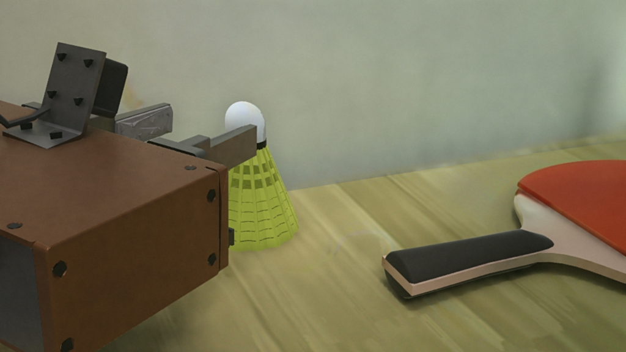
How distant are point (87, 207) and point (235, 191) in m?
0.179

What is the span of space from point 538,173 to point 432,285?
0.520 ft

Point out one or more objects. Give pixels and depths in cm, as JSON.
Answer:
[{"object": "red ping pong paddle", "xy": [574, 205], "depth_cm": 43.1}]

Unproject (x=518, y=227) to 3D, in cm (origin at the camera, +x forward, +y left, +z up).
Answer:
(43.9, -12.8, -3.2)

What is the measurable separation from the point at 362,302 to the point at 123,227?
17.0 cm

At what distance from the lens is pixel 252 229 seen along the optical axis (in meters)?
0.405

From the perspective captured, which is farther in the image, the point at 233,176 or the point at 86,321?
the point at 233,176

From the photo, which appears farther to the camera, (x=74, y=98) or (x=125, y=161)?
(x=74, y=98)

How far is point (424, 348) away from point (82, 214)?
179mm

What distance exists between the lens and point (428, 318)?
352mm

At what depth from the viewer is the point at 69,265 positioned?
20.9 centimetres

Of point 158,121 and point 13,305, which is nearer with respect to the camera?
point 13,305

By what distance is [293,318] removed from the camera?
1.147 feet

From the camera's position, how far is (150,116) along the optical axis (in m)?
0.370

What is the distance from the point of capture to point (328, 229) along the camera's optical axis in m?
0.431

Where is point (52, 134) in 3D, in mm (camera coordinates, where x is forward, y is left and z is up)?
(277, 102, 16)

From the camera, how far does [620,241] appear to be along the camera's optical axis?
393 mm

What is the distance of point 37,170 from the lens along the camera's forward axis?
0.830 feet
